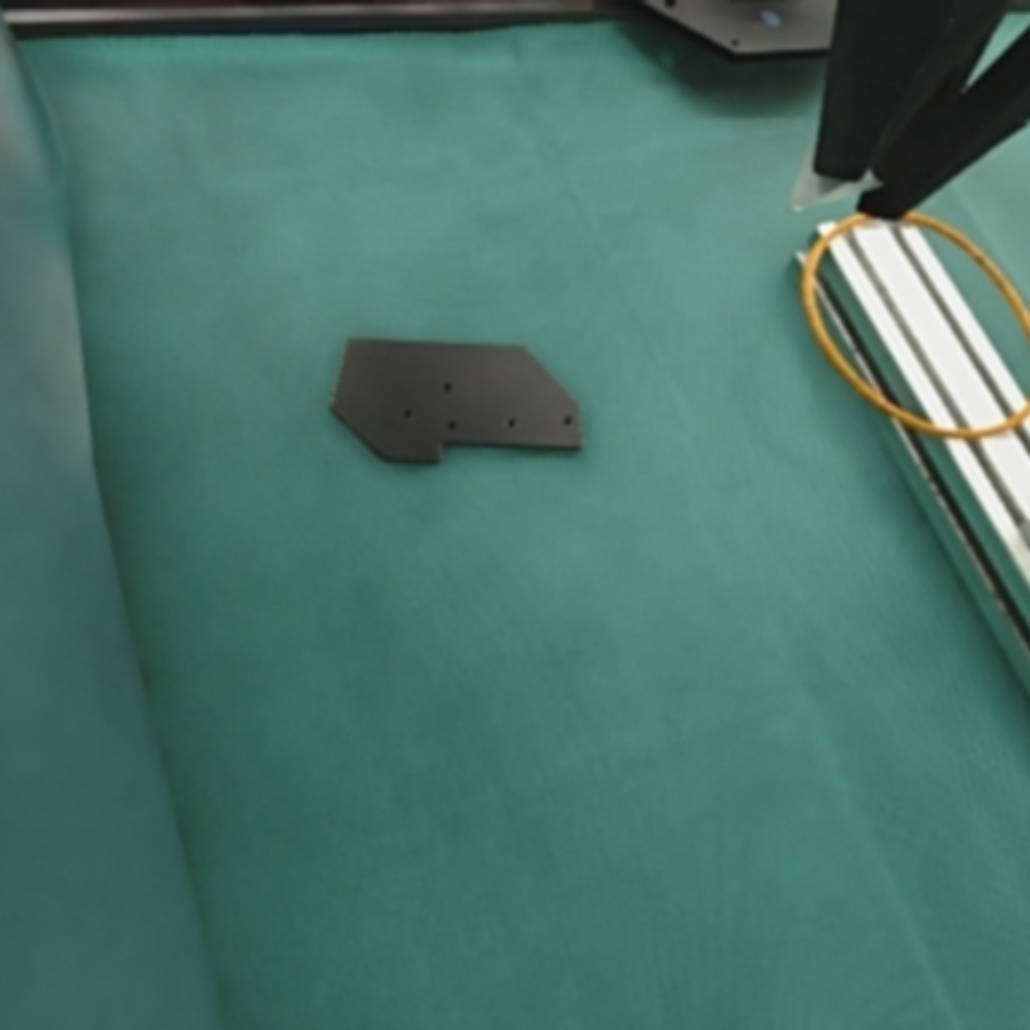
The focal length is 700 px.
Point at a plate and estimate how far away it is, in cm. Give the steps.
Pixel: (504, 394)
Endpoints: (331, 398), (581, 409)
Size in the image = √((581 - 331)² + (409 - 398)²) = 250 px
Actual size ≈ 10.0 cm
Distance = focal length × actual size / size in the image = 700 × 10.0 / 250 = 28.0 cm
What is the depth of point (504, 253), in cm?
32.2
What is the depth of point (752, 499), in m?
0.309
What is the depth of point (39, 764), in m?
0.180
